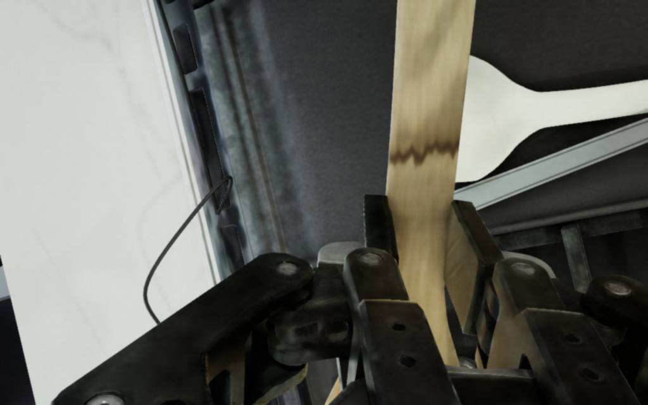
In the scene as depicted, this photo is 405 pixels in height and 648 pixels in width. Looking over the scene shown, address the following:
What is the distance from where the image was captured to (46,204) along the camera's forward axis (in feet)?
2.074

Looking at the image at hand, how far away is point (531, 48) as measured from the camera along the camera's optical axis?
374 mm

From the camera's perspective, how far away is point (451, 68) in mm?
162

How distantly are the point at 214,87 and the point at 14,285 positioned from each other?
0.381 metres

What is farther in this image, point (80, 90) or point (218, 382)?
point (80, 90)

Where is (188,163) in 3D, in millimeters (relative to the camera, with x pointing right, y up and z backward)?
(-119, 34, -503)

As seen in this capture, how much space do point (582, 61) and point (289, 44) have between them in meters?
0.212

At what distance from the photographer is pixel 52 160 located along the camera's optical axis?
62.0 cm

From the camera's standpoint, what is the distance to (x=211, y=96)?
0.485 metres

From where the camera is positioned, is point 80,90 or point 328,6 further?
point 80,90

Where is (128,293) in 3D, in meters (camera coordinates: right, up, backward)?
(-0.201, -0.093, -0.592)

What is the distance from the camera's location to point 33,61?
24.27 inches

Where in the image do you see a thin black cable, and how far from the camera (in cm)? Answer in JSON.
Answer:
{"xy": [157, 260], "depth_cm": 46.4}

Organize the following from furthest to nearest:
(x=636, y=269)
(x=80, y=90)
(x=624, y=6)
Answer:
(x=80, y=90) → (x=636, y=269) → (x=624, y=6)

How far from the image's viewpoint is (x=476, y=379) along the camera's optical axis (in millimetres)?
97

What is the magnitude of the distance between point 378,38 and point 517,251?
19.8cm

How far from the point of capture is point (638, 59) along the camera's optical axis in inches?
13.69

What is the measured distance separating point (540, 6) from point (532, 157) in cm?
9.6
